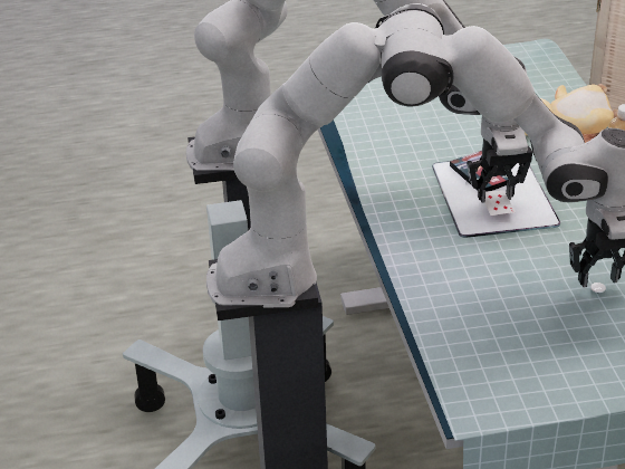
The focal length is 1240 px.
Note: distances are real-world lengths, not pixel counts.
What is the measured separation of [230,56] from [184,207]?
1.436 meters

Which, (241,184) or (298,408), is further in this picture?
(241,184)

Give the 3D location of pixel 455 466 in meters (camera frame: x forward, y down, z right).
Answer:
(3.096, 0.577, 0.357)

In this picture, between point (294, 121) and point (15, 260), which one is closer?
point (294, 121)

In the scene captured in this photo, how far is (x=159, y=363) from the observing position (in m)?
3.142

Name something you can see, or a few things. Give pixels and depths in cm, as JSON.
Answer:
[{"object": "playing card", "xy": [496, 203], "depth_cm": 270.8}]

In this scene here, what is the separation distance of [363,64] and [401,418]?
1.346m

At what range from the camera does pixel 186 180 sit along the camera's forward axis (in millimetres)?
4189

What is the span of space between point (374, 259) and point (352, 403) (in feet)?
2.589

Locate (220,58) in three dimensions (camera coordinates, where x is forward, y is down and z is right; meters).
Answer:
(2.670, -0.379, -0.198)

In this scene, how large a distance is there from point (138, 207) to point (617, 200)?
209.0 cm

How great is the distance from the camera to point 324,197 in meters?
4.080

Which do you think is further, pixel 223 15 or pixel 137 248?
pixel 137 248

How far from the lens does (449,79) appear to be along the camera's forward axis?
7.043 ft

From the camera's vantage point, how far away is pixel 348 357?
343.6 cm

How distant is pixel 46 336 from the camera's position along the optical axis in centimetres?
355.1

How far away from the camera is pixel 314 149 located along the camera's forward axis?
432.3 cm

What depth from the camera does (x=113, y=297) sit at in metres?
3.687
